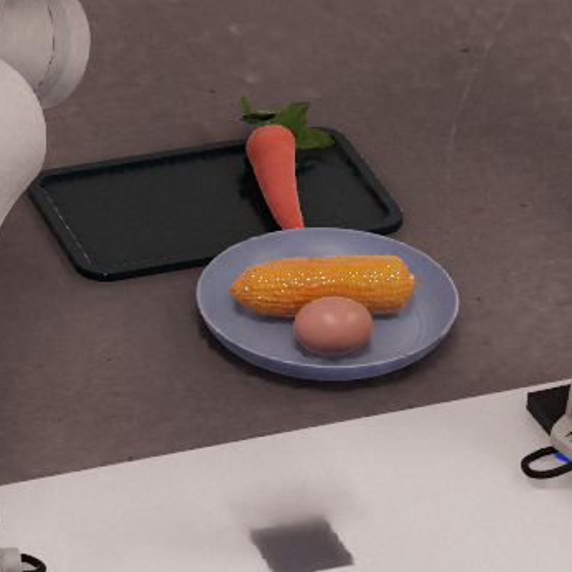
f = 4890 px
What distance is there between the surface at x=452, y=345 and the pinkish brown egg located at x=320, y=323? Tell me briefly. Close to 11 centimetres.
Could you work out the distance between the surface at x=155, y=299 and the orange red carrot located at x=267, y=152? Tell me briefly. approx 19 centimetres
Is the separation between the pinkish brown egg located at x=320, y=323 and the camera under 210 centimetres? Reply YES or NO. NO
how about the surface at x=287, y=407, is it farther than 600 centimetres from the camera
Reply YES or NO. NO
